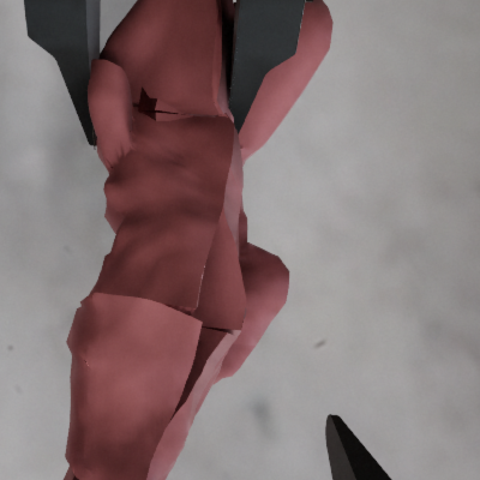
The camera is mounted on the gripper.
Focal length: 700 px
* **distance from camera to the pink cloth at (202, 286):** 15.1 cm
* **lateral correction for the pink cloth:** right
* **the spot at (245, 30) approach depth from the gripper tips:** 3.8 cm
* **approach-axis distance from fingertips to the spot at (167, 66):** 4.9 cm
